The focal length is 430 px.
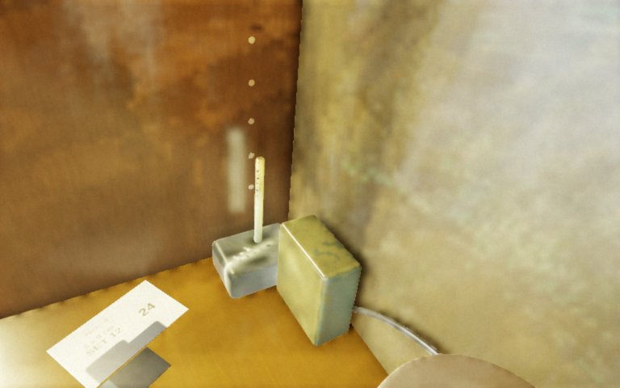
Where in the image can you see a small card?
[98,362]

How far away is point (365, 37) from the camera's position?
10.01 inches

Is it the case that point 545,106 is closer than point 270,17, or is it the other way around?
point 545,106

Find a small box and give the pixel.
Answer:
(328, 302)

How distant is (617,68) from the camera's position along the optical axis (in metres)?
0.142

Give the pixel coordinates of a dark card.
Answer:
[132,374]

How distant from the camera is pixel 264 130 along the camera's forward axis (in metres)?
0.355

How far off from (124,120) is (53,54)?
0.188 feet

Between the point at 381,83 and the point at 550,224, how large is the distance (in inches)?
4.79

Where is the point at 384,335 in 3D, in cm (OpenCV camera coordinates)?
(5.4, 10.2, 31.1)

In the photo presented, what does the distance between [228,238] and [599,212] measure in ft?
0.951

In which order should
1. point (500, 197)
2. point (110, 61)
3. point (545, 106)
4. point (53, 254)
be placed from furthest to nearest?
point (53, 254), point (110, 61), point (500, 197), point (545, 106)

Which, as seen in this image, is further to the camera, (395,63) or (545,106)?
(395,63)

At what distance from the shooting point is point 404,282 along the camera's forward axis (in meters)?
0.275

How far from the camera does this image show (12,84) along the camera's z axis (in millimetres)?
250

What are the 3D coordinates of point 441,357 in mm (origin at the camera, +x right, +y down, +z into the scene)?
(41, 51, 133)

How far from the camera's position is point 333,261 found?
0.994ft

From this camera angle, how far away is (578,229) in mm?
166

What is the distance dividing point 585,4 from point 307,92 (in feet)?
0.688

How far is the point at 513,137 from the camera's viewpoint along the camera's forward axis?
0.596 ft
